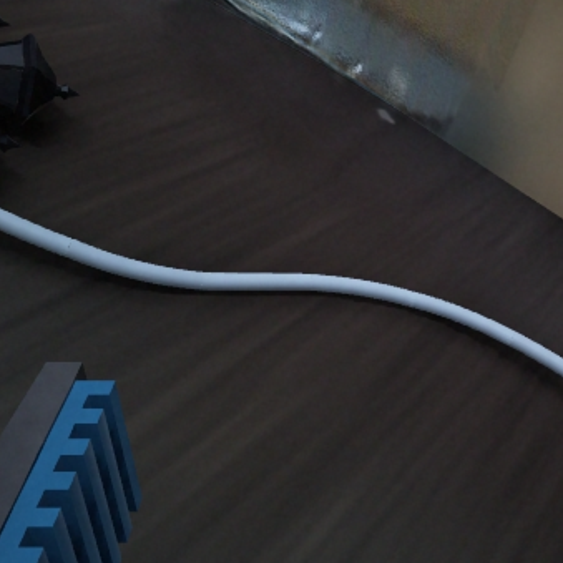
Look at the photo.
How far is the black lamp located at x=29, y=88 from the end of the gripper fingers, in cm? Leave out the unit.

20.1

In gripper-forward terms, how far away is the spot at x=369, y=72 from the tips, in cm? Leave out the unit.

29.5

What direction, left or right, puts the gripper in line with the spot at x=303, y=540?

left

